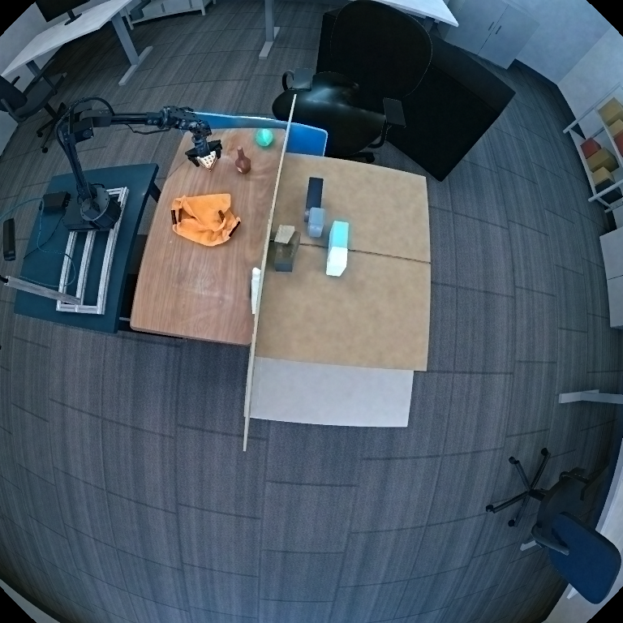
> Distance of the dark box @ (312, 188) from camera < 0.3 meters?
No
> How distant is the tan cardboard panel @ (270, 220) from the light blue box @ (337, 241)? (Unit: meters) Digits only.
0.139
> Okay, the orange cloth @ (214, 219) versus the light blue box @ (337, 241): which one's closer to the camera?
light blue box
